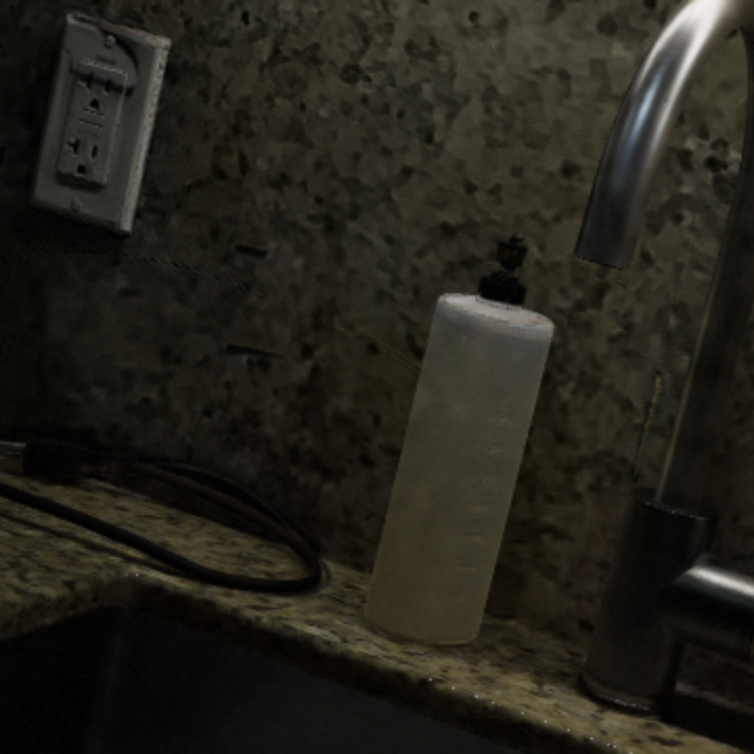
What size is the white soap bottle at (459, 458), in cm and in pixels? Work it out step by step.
Physical span ≈ 17.7 cm
Opposite edges: (414, 644), (497, 308)
Apparent span = √((497 - 414)² + (644 - 308)²) = 346 px
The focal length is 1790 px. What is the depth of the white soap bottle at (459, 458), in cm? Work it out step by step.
Depth = focal length · physical span / apparent span = 1790 · 17.7 / 346 = 91.6 cm
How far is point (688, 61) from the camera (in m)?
0.704
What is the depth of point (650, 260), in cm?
94.8
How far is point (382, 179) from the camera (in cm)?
99.2
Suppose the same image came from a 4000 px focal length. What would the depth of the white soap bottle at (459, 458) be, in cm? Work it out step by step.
Depth = focal length · physical span / apparent span = 4000 · 17.7 / 346 = 204.6 cm
